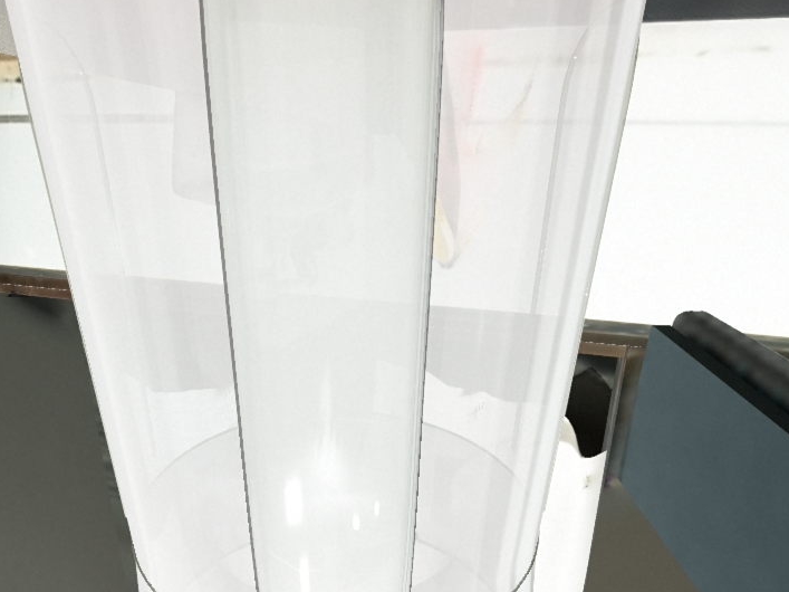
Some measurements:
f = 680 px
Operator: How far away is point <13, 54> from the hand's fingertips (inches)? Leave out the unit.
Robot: 14.4
